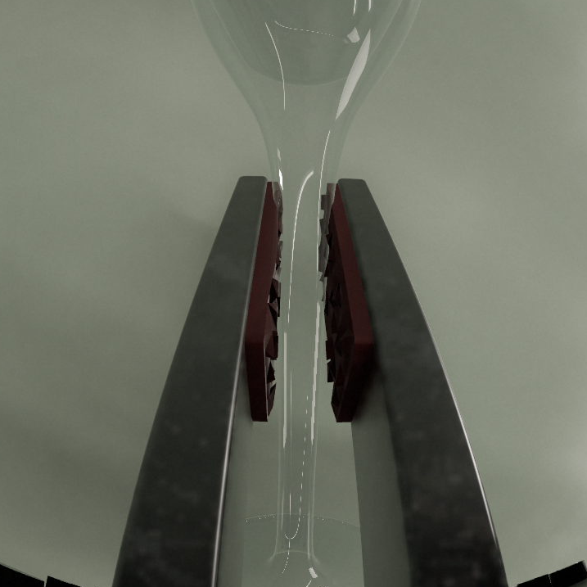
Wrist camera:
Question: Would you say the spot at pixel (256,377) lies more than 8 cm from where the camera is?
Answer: Nope

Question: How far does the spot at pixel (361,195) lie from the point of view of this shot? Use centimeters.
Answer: 6.1

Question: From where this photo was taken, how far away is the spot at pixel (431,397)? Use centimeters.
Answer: 3.1

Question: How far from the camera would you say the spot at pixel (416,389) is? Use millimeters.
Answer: 32

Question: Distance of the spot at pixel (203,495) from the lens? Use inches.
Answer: 0.9

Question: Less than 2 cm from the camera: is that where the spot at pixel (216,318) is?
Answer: Nope

